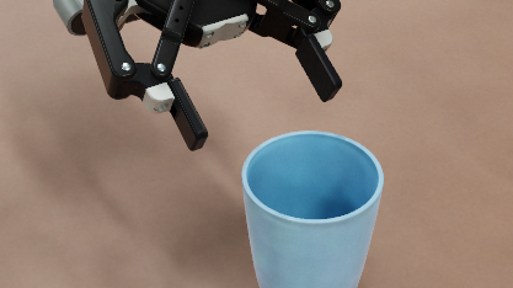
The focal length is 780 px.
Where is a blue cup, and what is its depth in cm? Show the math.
Position in the image: (304, 229)
Edge pixels: (247, 228), (373, 228)
Size in the image = 373 − 247 = 126 px
Real size ≈ 7.1 cm
Depth = focal length × real size ÷ size in the image = 780 × 7.1 ÷ 126 = 44.0 cm
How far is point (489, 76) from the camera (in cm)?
70.4
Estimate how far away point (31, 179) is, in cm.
58.4
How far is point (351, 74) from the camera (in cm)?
70.0
